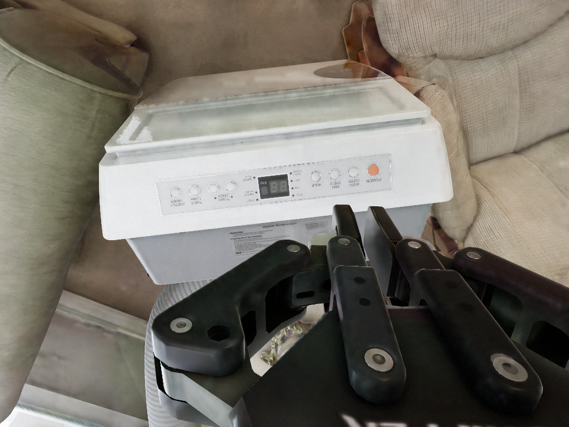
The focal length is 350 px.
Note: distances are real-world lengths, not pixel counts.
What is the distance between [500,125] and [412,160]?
0.548m

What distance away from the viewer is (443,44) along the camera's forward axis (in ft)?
2.459

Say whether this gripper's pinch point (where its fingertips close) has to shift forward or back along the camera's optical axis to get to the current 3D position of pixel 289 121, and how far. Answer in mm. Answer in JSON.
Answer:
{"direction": "forward", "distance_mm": 314}

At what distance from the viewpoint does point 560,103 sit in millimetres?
834

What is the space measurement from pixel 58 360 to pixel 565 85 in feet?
5.612

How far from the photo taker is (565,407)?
0.069 metres

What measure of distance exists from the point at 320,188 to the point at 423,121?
0.169 metres

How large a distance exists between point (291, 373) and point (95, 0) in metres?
1.320

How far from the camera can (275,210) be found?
47.6 centimetres

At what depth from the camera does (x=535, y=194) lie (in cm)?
78.5

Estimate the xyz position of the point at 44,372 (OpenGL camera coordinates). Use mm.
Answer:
(-805, -534, -1179)

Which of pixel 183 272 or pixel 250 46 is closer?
pixel 183 272

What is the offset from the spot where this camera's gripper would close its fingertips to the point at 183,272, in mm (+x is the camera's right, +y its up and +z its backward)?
(-197, -89, -390)

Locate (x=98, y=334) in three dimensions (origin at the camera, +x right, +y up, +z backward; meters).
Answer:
(-0.741, -0.480, -1.395)

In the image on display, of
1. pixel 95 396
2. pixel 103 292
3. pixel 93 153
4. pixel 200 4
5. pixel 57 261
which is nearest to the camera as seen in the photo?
pixel 93 153

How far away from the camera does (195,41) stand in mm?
1114

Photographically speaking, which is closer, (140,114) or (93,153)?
(140,114)

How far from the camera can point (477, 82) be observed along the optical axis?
809 mm

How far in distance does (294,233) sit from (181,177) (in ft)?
0.586

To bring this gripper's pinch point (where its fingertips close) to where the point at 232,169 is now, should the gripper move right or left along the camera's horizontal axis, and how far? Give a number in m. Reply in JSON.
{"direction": "left", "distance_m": 0.103}

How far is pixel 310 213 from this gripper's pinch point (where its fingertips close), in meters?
0.308

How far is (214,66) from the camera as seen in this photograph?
1.147 m

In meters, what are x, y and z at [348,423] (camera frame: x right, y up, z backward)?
(0.012, -0.039, -0.065)

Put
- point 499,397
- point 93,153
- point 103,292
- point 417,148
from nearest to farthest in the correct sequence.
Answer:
point 499,397 < point 417,148 < point 93,153 < point 103,292

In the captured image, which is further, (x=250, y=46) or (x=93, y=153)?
(x=250, y=46)

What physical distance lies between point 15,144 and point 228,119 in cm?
33.6

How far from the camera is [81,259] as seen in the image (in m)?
1.411
